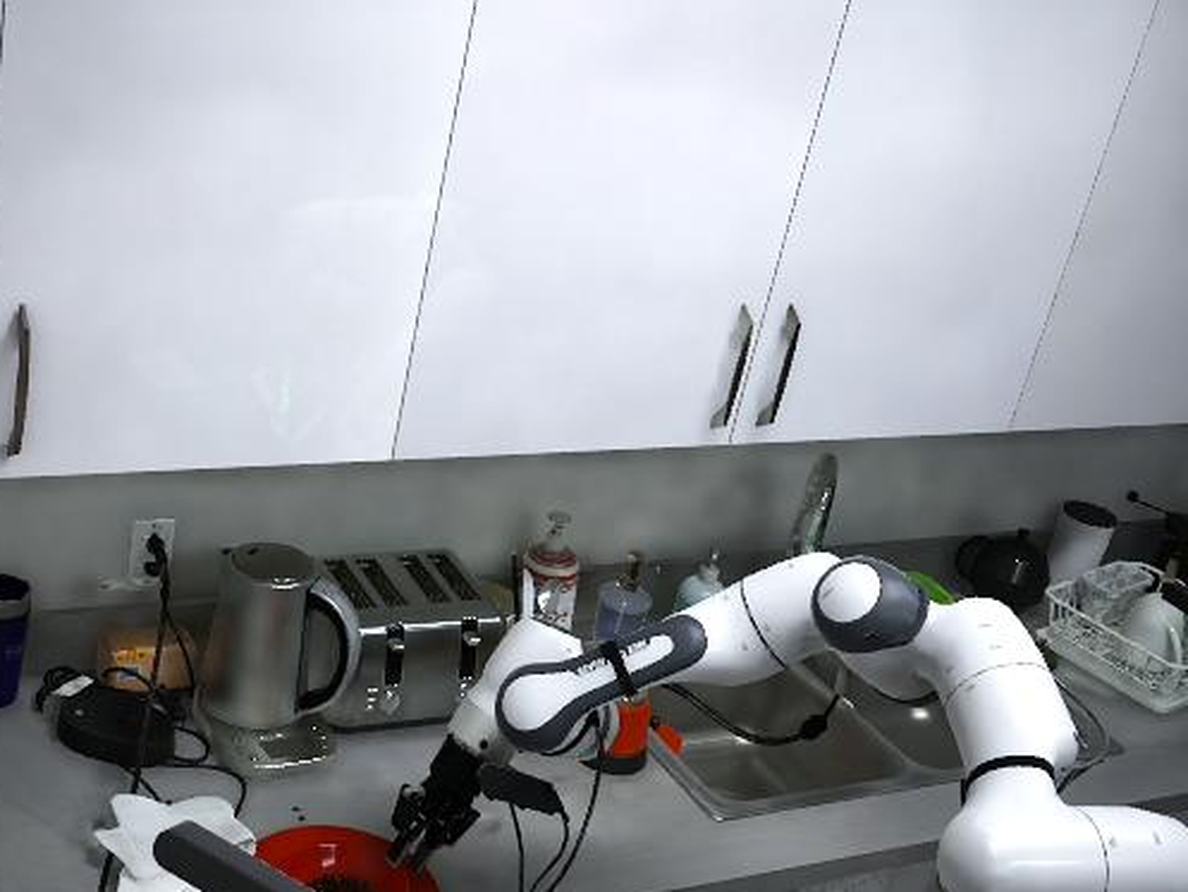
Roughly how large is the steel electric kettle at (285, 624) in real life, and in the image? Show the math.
Real span ≈ 25.2 cm
Edge pixels: (271, 728), (296, 547)
Span in pixels = √((296 - 271)² + (728 - 547)²) = 183 px
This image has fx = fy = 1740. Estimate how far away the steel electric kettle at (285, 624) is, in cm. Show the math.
Distance from the camera = focal length × real span / span in pixels = 1740 × 25.2 / 183 = 239.6 cm
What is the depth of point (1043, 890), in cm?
155.4
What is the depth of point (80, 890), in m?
2.069
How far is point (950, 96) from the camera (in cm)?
227.9
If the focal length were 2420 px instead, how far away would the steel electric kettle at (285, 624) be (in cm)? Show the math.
Distance from the camera = focal length × real span / span in pixels = 2420 × 25.2 / 183 = 333.2 cm
